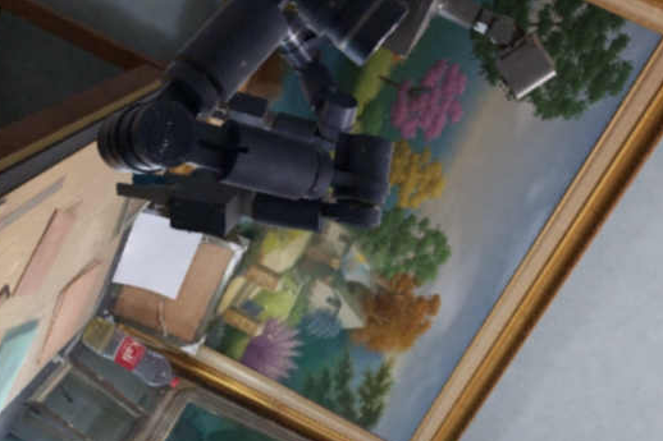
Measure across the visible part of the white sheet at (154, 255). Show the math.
True span ≈ 19.8 cm
Edge pixels: (125, 244), (188, 268)
Span in pixels = sqrt((188 - 125)^2 + (268 - 244)^2) = 67 px
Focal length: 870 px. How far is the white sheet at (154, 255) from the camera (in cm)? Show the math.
Depth = focal length * true span / span in pixels = 870 * 19.8 / 67 = 257.1 cm
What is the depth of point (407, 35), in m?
1.342
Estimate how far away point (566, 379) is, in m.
2.510
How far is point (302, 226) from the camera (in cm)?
109.3
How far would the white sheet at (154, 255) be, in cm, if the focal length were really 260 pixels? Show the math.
Depth = focal length * true span / span in pixels = 260 * 19.8 / 67 = 76.8 cm
